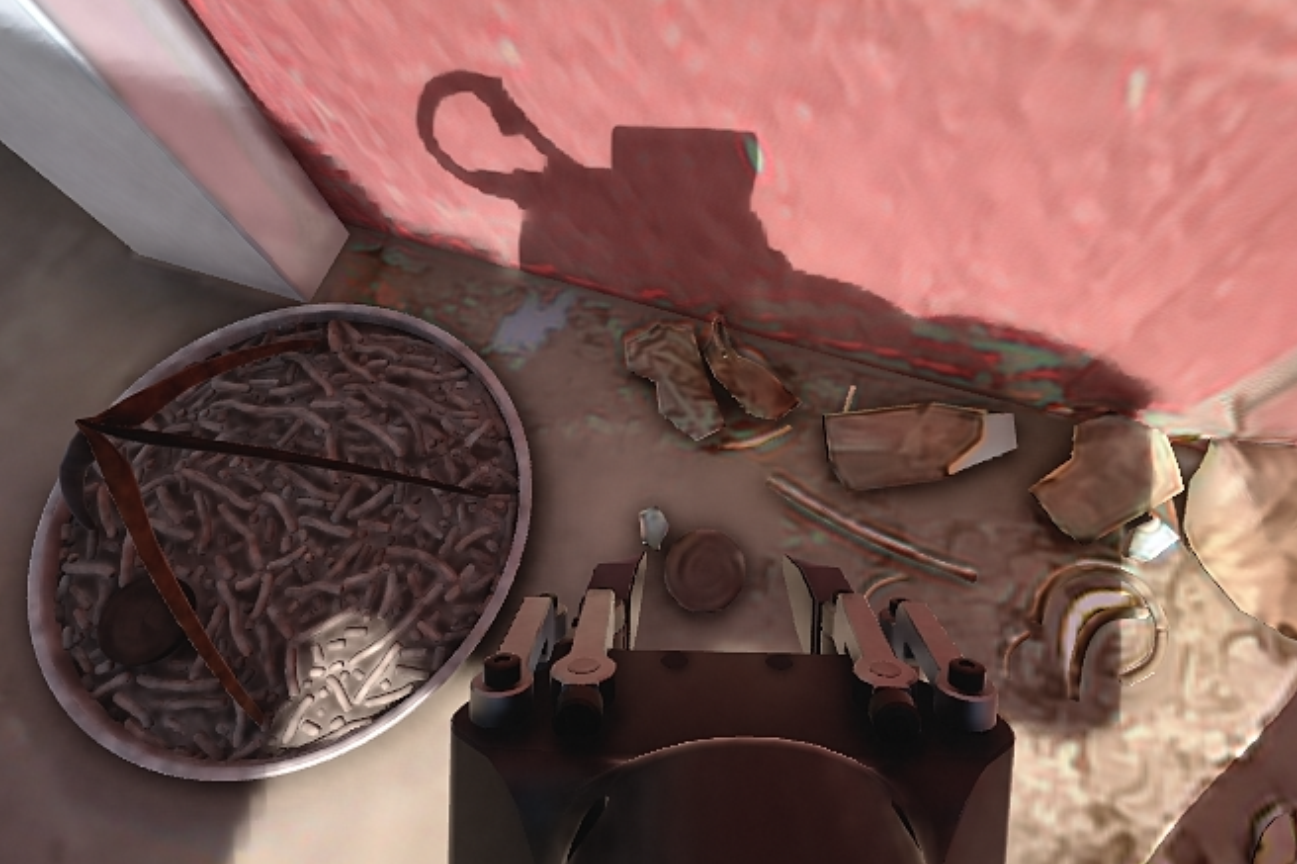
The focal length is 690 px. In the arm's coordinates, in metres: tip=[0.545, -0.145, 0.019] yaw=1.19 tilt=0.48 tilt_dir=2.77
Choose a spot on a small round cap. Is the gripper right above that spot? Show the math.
Small round cap: at (692, 572)
Spot straight below the gripper: (713, 566)
Gap right in the picture ≈ -0.007 m
Gap up in the picture ≈ -0.002 m
Picture right, in the arm's axes = (cos(yaw), sin(yaw)) = (cos(1.19), sin(1.19)) = (0.372, 0.928)
Picture up, in the arm's axes = (-sin(yaw), cos(yaw)) = (-0.928, 0.372)
Move = gap right × picture right + gap up × picture up = -0.007 × (0.372, 0.928) + (-0.002) × (-0.928, 0.372) = (-0.001, -0.007) m
New position = tip + move = (0.545, -0.145) + (-0.001, -0.007) = (0.544, -0.152) m
Length of the move = √((-0.001)² + (-0.007)²) = 0.007 m
Lined up (within 0.02 m)? 0.007 < 0.02, so yes
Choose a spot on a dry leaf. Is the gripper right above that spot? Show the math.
Dry leaf: at (1250, 501)
Spot straight below the gripper: (713, 566)
Gap right in the picture ≈ 0.191 m
Gap up in the picture ≈ 0.025 m
Picture right, in the arm's axes = (cos(yaw), sin(yaw)) = (cos(1.19), sin(1.19)) = (0.372, 0.928)
Picture up, in the arm's axes = (-sin(yaw), cos(yaw)) = (-0.928, 0.372)
Move = gap right × picture right + gap up × picture up = 0.191 × (0.372, 0.928) + 0.025 × (-0.928, 0.372) = (0.048, 0.187) m
New position = tip + move = (0.545, -0.145) + (0.048, 0.187) = (0.593, 0.042) m
Length of the move = √(0.048² + 0.187²) = 0.193 m
Lined up (within 0.02 m)? 0.193 ≥ 0.02, so no
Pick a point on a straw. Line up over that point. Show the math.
Straw: at (872, 540)
Spot straight below the gripper: (713, 566)
Gap right in the picture ≈ 0.058 m
Gap up in the picture ≈ 0.011 m
Picture right, in the arm's axes = (cos(yaw), sin(yaw)) = (cos(1.19), sin(1.19)) = (0.372, 0.928)
Picture up, in the arm's axes = (-sin(yaw), cos(yaw)) = (-0.928, 0.372)
Move = gap right × picture right + gap up × picture up = 0.058 × (0.372, 0.928) + 0.011 × (-0.928, 0.372) = (0.011, 0.058) m
New position = tip + move = (0.545, -0.145) + (0.011, 0.058) = (0.556, -0.087) m
Length of the move = √(0.011² + 0.058²) = 0.059 m
Already lined up (within 0.02 m)? 0.059 ≥ 0.02, so no
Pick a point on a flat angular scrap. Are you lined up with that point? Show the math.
Flat angular scrap: at (853, 445)
Spot straight below the gripper: (713, 566)
Gap right in the picture ≈ 0.052 m
Gap up in the picture ≈ 0.046 m
Picture right, in the arm's axes = (cos(yaw), sin(yaw)) = (cos(1.19), sin(1.19)) = (0.372, 0.928)
Picture up, in the arm's axes = (-sin(yaw), cos(yaw)) = (-0.928, 0.372)
Move = gap right × picture right + gap up × picture up = 0.052 × (0.372, 0.928) + 0.046 × (-0.928, 0.372) = (-0.023, 0.065) m
New position = tip + move = (0.545, -0.145) + (-0.023, 0.065) = (0.522, -0.080) m
Length of the move = √((-0.023)² + 0.065²) = 0.069 m
Lined up (within 0.02 m)? 0.069 ≥ 0.02, so no
